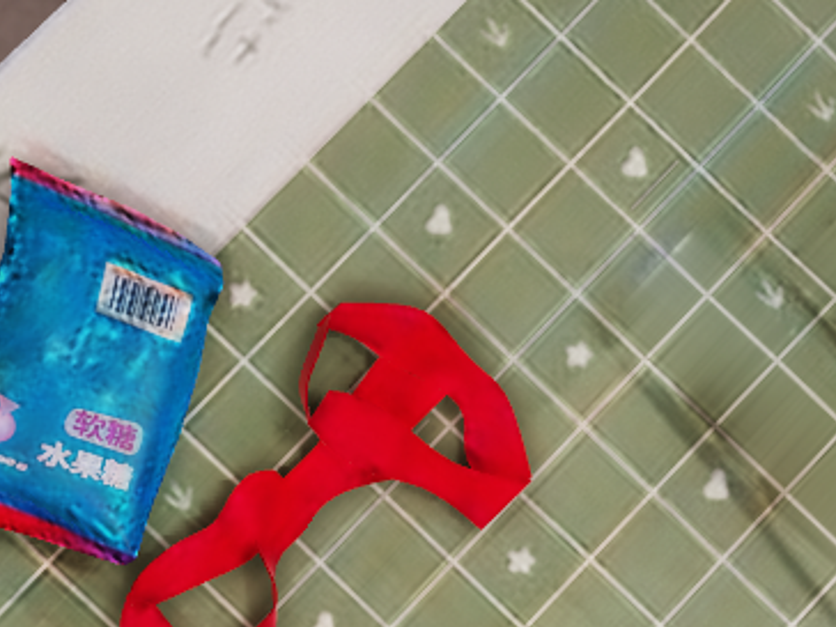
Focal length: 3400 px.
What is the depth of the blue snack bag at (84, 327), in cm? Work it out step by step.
True size ≈ 18.0 cm
Opposite edges: (8, 530), (129, 207)
Apparent size = √((129 − 8)² + (530 − 207)²) = 345 px
Depth = focal length × true size / apparent size = 3400 × 18.0 / 345 = 177.4 cm
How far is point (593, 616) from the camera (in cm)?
177.5
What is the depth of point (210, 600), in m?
1.76
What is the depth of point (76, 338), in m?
1.73
